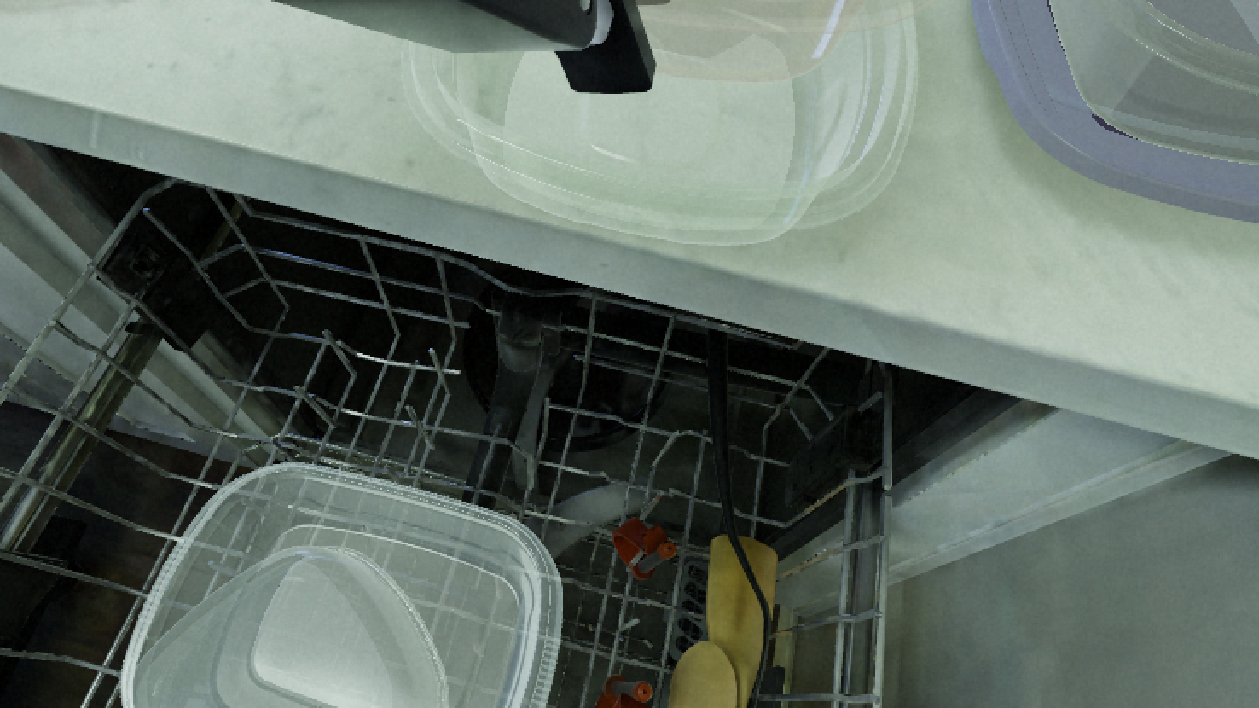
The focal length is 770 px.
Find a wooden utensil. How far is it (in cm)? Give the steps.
Location: (707, 674)
Edge pixels: (670, 690), (736, 690)
Size in the image = 736 - 670 = 66 px
Real size ≈ 4.6 cm
Depth = focal length · real size / size in the image = 770 · 4.6 / 66 = 53.7 cm
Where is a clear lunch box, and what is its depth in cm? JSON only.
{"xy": [469, 632], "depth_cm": 46.1}
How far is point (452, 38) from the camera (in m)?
0.125
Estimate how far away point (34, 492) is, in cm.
49.9
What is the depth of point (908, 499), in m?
0.543
